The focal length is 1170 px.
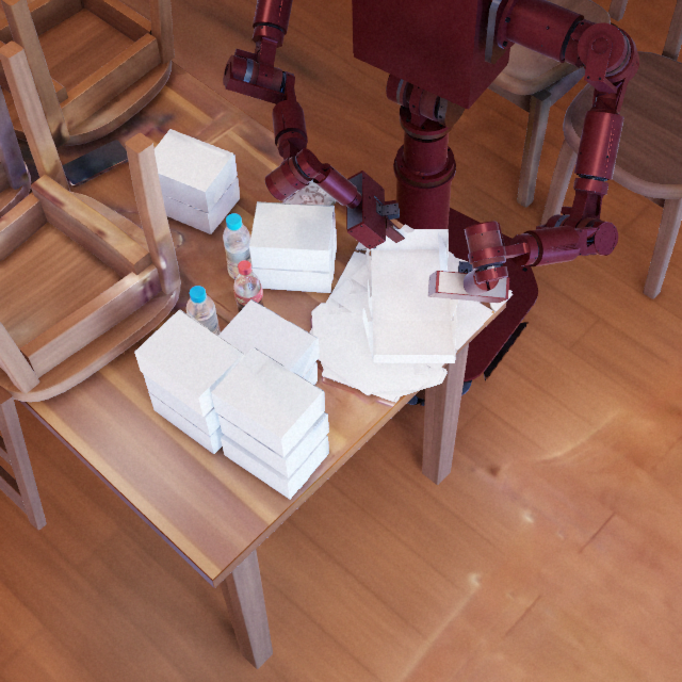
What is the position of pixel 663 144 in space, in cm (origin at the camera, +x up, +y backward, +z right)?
(51.8, -309.1, 85.0)

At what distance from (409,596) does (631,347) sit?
0.969 metres

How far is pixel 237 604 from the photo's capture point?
245.6cm

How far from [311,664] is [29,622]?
27.54 inches

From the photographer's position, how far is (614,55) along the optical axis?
2.092 meters

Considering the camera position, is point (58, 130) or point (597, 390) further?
point (597, 390)

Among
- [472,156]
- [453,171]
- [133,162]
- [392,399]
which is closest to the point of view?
[133,162]

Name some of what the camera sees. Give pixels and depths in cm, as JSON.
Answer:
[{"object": "black phone", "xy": [95, 163], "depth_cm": 267.8}, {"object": "upturned chair", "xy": [74, 249], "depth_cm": 249.3}]

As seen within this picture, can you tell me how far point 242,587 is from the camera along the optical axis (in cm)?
238.0

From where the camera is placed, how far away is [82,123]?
2709mm

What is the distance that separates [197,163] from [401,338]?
58.2cm

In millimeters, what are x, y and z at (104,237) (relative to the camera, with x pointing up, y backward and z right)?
(210, -2364, -476)

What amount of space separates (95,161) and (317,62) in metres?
1.466

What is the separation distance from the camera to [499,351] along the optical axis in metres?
3.009

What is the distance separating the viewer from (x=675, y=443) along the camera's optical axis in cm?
309.9

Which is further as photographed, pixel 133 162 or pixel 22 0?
pixel 22 0

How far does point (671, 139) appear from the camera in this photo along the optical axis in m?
3.100

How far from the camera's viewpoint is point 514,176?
3.648 m
